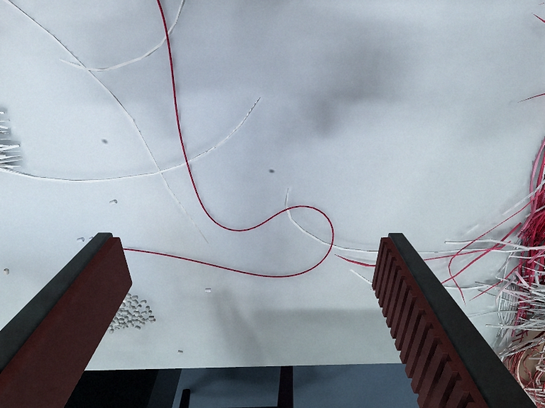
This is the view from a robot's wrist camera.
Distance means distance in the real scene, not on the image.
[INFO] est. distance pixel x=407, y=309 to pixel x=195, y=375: 52.7 inches.
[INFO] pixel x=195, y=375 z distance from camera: 47.9 inches.
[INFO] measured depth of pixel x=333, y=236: 8.4 inches.
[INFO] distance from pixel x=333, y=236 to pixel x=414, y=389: 5.4 inches.
